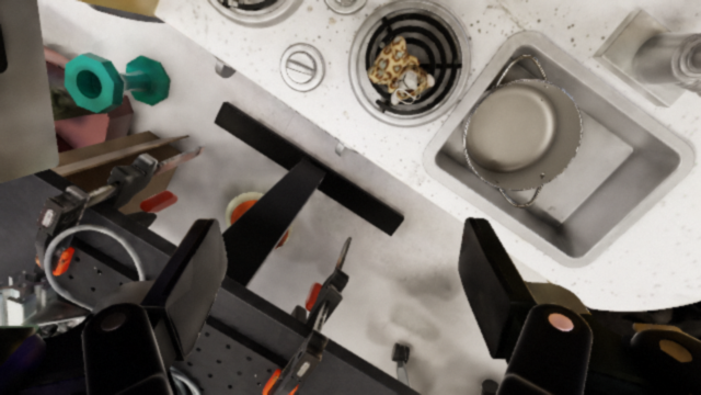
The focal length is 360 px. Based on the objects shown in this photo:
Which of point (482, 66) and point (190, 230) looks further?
point (482, 66)

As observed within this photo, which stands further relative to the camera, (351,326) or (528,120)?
(351,326)

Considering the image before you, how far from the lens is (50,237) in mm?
326

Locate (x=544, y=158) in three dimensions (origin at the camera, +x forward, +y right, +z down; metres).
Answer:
(0.464, 0.251, -0.050)

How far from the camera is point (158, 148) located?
3.409ft

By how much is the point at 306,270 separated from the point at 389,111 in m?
0.869

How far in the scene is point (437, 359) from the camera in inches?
48.50

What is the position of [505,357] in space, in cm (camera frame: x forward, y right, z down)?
(8.9, 3.8, 3.9)

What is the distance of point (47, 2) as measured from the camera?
0.998m

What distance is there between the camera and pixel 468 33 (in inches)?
15.07

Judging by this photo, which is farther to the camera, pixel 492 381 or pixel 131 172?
pixel 492 381

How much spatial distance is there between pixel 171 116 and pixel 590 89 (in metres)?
1.046

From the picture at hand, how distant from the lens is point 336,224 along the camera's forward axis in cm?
111.0

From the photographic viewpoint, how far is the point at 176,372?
39.0 centimetres

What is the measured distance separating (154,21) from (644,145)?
2.129 feet

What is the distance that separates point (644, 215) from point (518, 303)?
17.99 inches

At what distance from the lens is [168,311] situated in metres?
0.083
